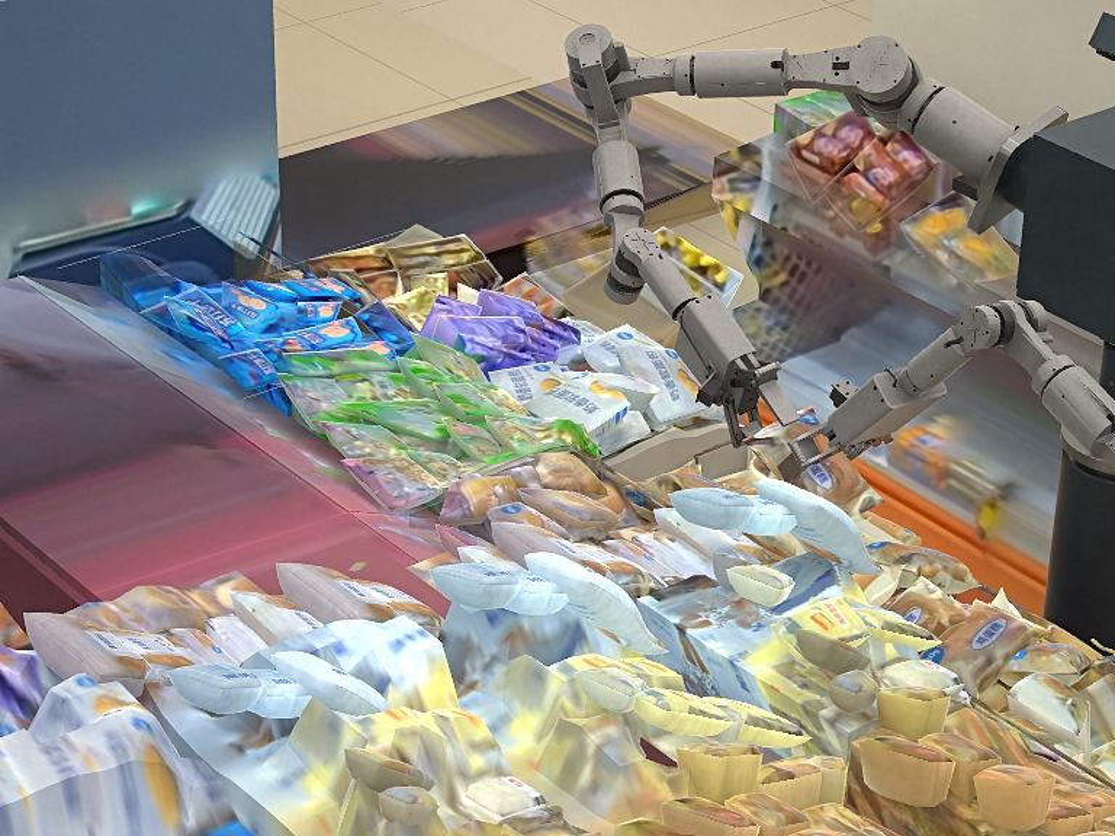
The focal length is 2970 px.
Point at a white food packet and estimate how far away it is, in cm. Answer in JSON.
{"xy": [643, 396], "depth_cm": 366.8}
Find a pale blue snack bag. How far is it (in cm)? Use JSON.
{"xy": [749, 520], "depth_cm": 314.3}
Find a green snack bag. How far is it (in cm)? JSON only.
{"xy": [514, 441], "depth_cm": 349.8}
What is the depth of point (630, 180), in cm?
367.9
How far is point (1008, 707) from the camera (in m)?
3.181
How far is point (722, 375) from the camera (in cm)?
347.8
